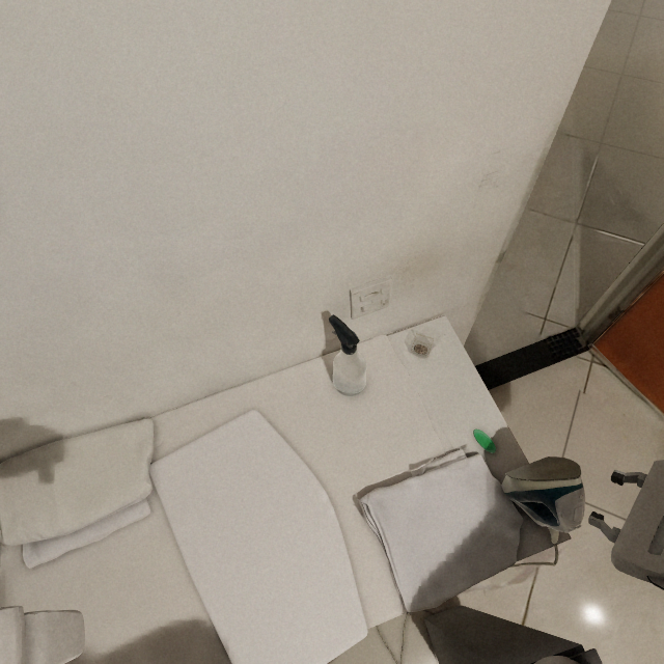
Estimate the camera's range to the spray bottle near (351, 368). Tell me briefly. About 102.1 cm.
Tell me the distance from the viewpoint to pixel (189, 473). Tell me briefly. 104.9 cm or so.
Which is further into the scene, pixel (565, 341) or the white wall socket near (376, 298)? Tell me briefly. Looks like pixel (565, 341).
